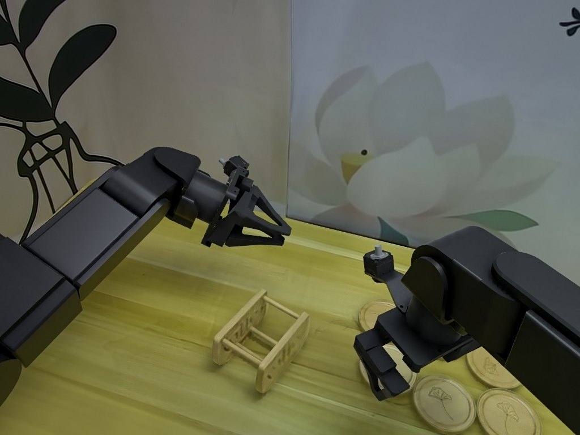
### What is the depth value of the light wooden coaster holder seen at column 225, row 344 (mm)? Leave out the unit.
596

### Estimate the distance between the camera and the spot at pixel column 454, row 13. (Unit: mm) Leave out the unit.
607

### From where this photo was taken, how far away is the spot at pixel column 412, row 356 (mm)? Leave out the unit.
453

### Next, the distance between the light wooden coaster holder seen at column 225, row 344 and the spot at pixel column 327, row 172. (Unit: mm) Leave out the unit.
342

